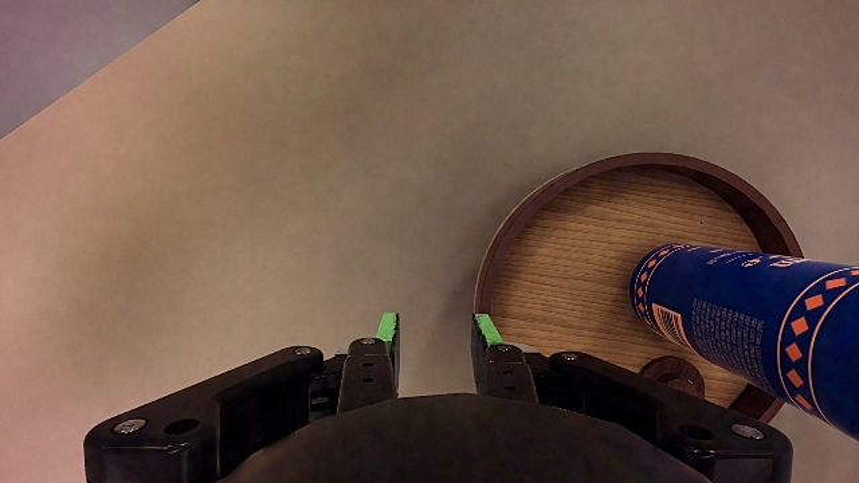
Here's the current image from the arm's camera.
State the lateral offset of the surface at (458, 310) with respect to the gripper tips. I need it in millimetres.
Right: 19 millimetres
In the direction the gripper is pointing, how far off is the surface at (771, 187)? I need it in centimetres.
11.5 centimetres
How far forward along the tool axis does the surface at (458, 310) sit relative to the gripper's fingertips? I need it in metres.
0.116 metres
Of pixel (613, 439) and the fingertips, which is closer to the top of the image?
The fingertips
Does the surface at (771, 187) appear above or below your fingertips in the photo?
Above
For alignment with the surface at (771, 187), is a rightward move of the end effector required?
Yes
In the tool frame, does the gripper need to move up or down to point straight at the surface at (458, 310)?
Down
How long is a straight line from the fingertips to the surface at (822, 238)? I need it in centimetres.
29.3 centimetres
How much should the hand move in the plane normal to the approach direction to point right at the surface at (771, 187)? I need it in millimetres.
Right: 230 millimetres; up: 70 millimetres
